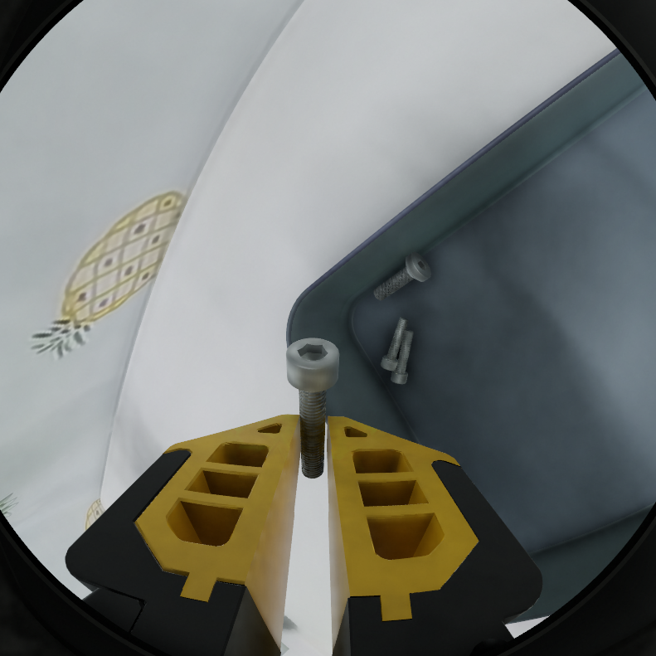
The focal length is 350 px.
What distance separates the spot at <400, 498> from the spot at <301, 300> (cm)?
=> About 8.9 cm
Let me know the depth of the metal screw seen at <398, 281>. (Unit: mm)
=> About 148 mm
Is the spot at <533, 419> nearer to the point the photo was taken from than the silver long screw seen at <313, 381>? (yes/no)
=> No
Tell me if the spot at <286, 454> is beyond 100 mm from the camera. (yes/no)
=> No
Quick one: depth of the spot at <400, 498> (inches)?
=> About 2.5 in
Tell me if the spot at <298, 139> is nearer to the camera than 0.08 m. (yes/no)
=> No
